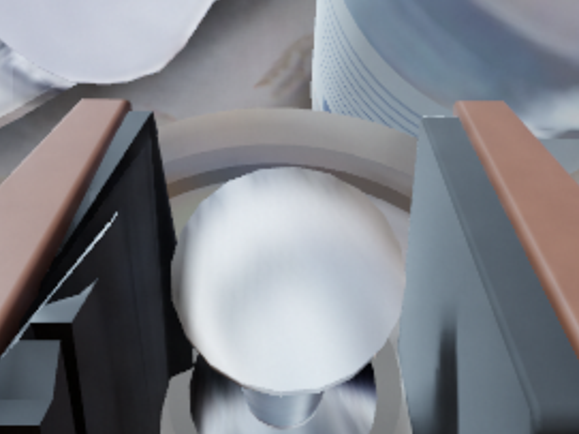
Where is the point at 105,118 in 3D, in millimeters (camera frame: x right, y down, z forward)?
(-14, -8, 58)

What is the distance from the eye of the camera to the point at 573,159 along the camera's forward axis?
108 mm

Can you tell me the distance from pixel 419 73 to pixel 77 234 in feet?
0.188

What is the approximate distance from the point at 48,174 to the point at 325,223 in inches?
0.75

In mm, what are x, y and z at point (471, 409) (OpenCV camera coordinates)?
(11, 11, 43)

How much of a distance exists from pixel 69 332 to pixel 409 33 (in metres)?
0.063

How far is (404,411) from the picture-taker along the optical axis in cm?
16.1

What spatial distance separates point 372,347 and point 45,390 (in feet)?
0.063

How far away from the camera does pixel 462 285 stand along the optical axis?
0.148 ft

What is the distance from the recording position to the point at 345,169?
0.086 metres

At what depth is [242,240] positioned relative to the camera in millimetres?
46

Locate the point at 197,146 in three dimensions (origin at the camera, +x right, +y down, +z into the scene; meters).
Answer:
(-0.010, -0.008, 0.079)

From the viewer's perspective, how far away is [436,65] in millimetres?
88

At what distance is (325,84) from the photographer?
13.6cm

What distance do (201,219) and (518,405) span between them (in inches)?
0.88

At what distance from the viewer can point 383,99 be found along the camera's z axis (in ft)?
0.354

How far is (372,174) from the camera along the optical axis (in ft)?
0.276
